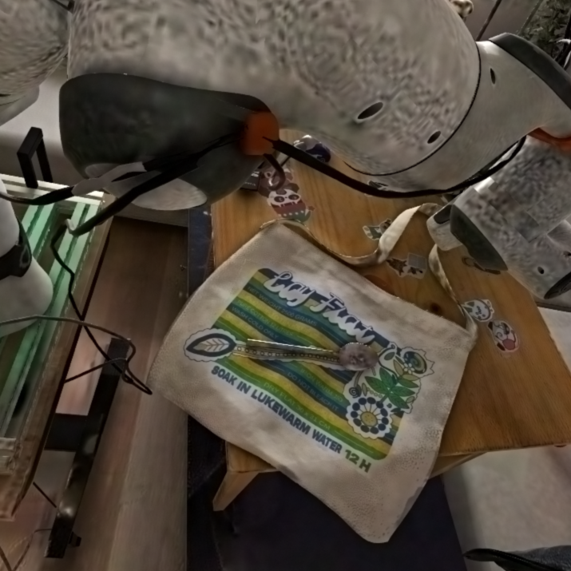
the bag at (x=384, y=442)-pixel (x=95, y=333) closer to camera	The bag at (x=384, y=442).
line length pixel (x=37, y=564) to the bag at (x=384, y=442)	43.3 inches.
direct distance the silver spoon at (x=350, y=358)–pixel (x=476, y=396)	6.9 inches.
pixel (x=348, y=419) / pixel (x=148, y=409) distance	41.6 inches.
the silver spoon at (x=350, y=358) z distance from camera	21.6 inches.
